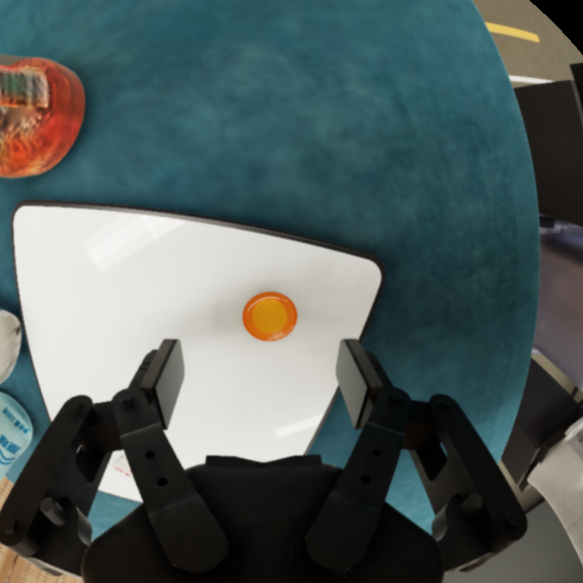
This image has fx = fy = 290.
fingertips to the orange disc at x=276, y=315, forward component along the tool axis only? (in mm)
The orange disc at x=276, y=315 is 20 millimeters ahead.

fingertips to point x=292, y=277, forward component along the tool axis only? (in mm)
Point x=292, y=277 is 30 millimeters ahead.

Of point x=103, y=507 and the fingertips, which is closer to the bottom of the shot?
Point x=103, y=507 is nearer the bottom of the shot than the fingertips.

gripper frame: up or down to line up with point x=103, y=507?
Move down.

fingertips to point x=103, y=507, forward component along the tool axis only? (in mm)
Point x=103, y=507 is 34 millimeters ahead.

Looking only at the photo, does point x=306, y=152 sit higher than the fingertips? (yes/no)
Yes.

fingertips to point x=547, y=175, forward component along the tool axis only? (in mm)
Point x=547, y=175 is 96 millimeters ahead.

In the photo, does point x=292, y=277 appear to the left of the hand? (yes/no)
No.

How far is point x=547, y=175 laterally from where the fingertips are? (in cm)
Best guess: 29.4 centimeters right.

